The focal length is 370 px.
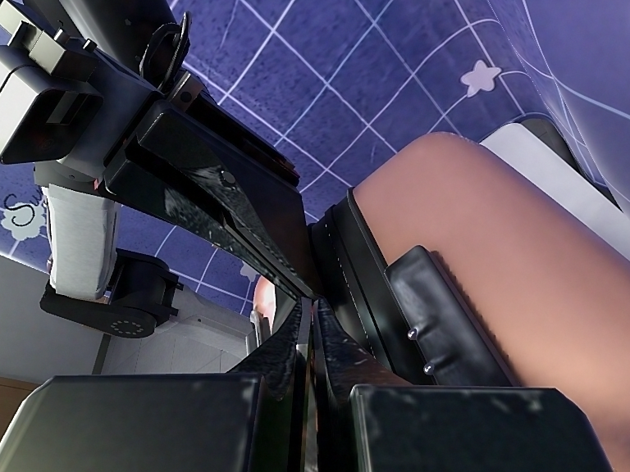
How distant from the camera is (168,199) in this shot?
18.9 centimetres

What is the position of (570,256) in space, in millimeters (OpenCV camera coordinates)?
(103, 8, 147)

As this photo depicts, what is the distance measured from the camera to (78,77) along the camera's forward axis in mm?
160

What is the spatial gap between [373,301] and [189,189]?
118mm

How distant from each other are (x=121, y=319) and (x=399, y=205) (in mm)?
372

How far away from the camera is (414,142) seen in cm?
24.5

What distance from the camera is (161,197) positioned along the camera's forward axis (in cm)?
18.8

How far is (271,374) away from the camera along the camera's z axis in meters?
0.077

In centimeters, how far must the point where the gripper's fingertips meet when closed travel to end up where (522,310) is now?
8.4

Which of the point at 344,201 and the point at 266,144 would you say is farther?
the point at 344,201

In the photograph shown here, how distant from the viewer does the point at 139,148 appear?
7.27 inches

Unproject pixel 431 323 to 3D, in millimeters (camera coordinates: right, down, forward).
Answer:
(48, 36, 152)

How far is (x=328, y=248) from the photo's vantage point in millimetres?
242

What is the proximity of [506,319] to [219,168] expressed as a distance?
14.8 centimetres

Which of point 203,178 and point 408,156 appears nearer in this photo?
point 203,178

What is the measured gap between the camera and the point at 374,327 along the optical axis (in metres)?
0.186

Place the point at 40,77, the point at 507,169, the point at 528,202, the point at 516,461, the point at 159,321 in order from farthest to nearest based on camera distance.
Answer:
1. the point at 159,321
2. the point at 507,169
3. the point at 528,202
4. the point at 40,77
5. the point at 516,461

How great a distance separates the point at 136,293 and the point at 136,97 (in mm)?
326

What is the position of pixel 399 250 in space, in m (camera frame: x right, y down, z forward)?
(0.046, 0.008, 0.201)

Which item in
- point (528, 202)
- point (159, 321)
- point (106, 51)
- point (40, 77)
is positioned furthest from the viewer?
point (159, 321)

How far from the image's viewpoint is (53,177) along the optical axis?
0.285m

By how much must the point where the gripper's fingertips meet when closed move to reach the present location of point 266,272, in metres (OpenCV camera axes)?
(-0.024, -0.004, 0.052)

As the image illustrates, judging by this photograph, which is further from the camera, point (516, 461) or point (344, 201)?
point (344, 201)

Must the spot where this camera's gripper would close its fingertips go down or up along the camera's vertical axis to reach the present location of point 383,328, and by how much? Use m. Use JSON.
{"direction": "down", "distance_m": 0.023}

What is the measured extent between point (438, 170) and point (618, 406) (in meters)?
0.136

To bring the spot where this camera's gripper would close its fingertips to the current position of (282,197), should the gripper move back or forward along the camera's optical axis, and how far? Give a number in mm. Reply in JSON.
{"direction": "forward", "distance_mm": 77}

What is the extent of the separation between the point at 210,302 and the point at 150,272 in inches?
3.91
